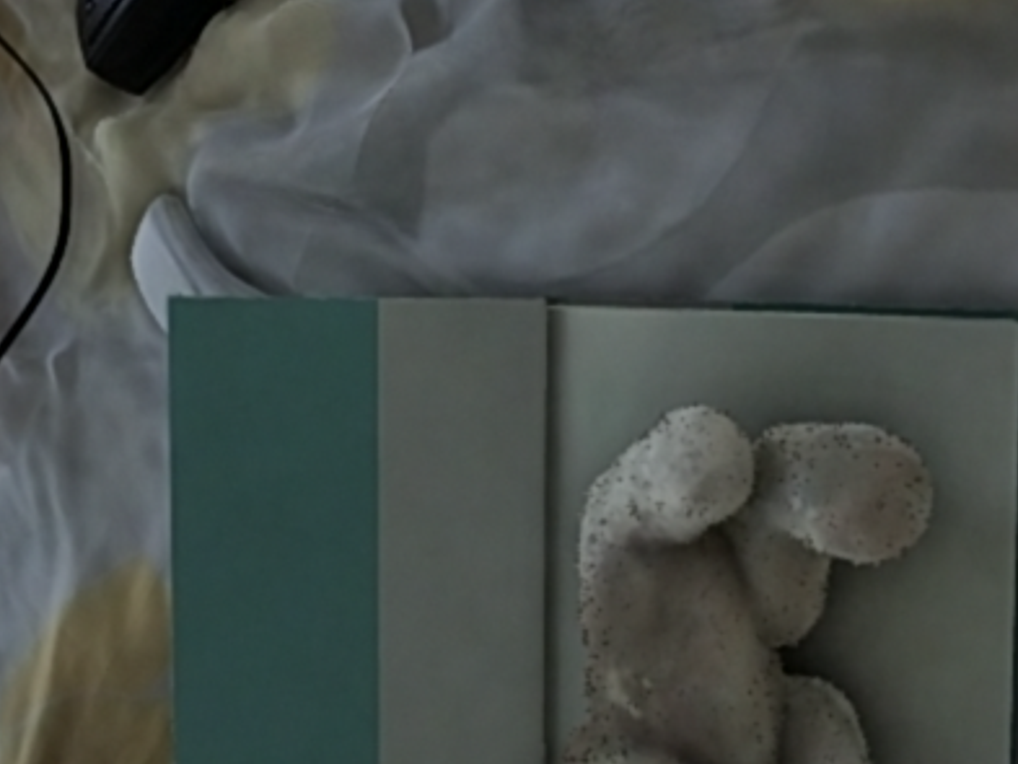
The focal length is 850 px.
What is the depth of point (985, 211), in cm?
27.0
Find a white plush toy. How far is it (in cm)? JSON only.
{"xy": [677, 596], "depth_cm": 23.9}
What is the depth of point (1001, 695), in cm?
24.1
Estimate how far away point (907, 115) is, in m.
0.280
